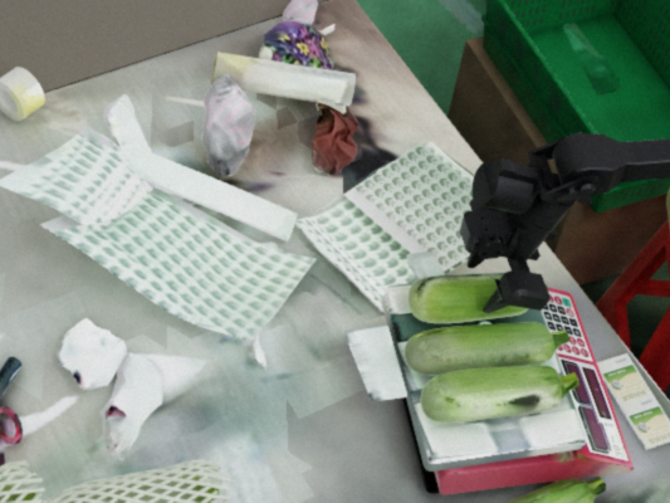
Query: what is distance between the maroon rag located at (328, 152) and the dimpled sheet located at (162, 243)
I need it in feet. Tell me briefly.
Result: Roughly 1.2 feet.
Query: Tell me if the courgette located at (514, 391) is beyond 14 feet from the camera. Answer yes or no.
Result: no
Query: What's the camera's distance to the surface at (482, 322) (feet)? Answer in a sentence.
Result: That's 6.7 feet.
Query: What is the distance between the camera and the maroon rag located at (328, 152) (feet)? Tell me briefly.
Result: 7.7 feet, roughly.
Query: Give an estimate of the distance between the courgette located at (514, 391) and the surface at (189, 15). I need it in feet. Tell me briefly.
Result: Approximately 3.2 feet.
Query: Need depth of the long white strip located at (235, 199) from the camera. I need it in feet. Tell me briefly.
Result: Roughly 7.2 feet from the viewpoint.
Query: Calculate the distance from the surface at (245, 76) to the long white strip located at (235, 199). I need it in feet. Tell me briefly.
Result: Roughly 0.8 feet.
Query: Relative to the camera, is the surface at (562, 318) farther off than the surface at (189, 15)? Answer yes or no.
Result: no
